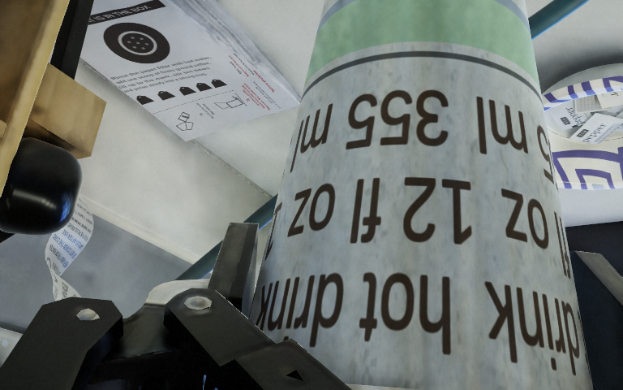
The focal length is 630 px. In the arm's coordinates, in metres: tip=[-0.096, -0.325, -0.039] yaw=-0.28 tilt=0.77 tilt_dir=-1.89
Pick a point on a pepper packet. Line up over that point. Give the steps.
Pepper packet: at (600, 129)
Going straight down, the gripper lands at: (405, 190)
Offset right in the picture: about 0.193 m
Offset up in the picture: about -0.237 m, after correcting for the viewing angle (in raw pixels, the point is above the landing spot)
Picture right, in the arm's axes = (cos(yaw), sin(yaw)) = (cos(-0.28), sin(-0.28)) = (0.961, -0.276)
Picture up, in the arm's axes = (-sin(yaw), cos(yaw)) = (0.276, 0.961)
Move = offset right * picture right + offset up * picture up = 0.193 * (0.961, -0.276) + (-0.237) * (0.276, 0.961) = (0.120, -0.281) m
Target = tip + move = (-0.096, -0.325) + (0.120, -0.281) = (0.024, -0.606) m
Length of the move = sqrt(0.120^2 + (-0.281)^2) = 0.306 m
Already lined up (within 0.02 m)? 0.306 >= 0.02, so no
